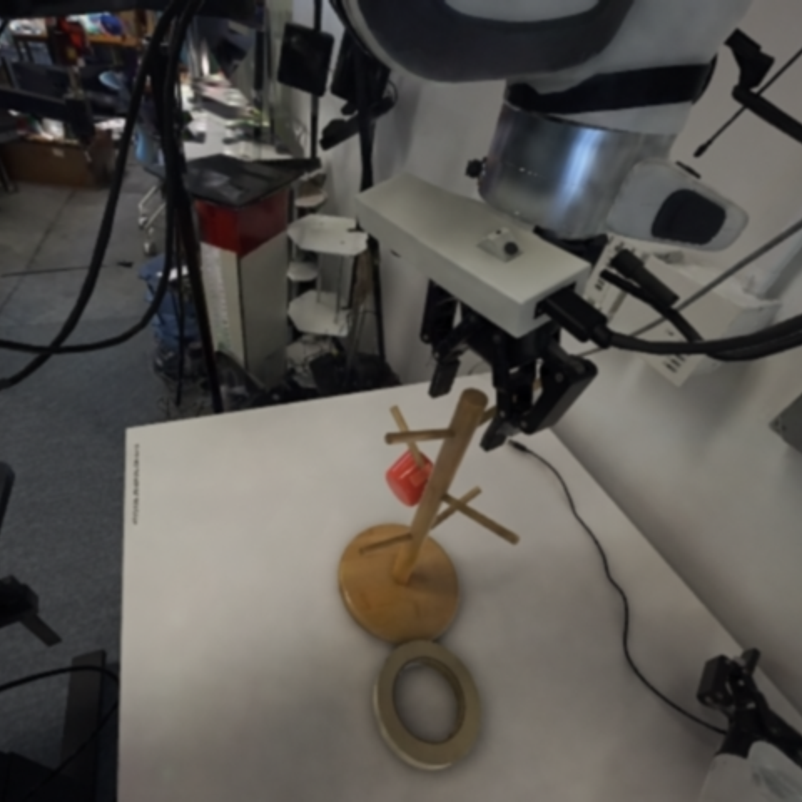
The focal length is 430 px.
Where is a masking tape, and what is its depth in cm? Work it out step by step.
Position in the image: (403, 749)
Edge pixels: (374, 704), (480, 704)
Span in the image = 480 - 374 = 106 px
Real span ≈ 11.9 cm
Depth = focal length · real span / span in the image = 430 · 11.9 / 106 = 48.3 cm
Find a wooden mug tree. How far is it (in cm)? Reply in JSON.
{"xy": [405, 600], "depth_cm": 56.5}
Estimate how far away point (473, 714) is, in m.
0.473
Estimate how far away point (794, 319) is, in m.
0.158
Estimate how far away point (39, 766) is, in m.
0.712
